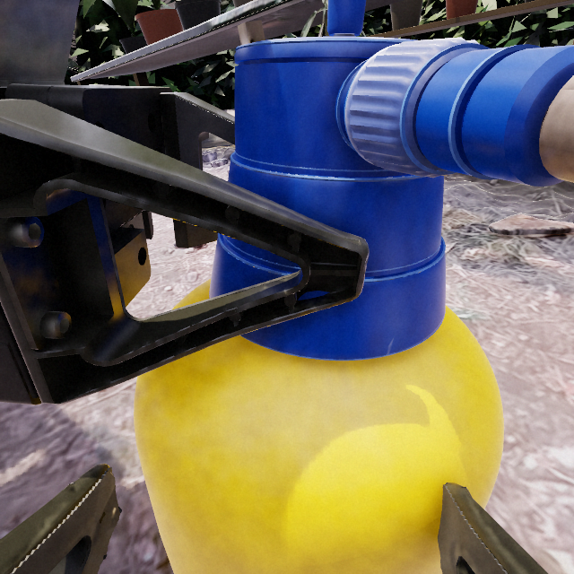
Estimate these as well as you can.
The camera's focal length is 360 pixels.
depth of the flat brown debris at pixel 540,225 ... 52.4 centimetres
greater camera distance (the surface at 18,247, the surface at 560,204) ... the surface at 560,204
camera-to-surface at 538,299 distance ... 40.6 centimetres
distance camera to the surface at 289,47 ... 7.1 centimetres
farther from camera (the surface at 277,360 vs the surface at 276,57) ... the surface at 277,360
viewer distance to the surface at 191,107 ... 13.3 centimetres
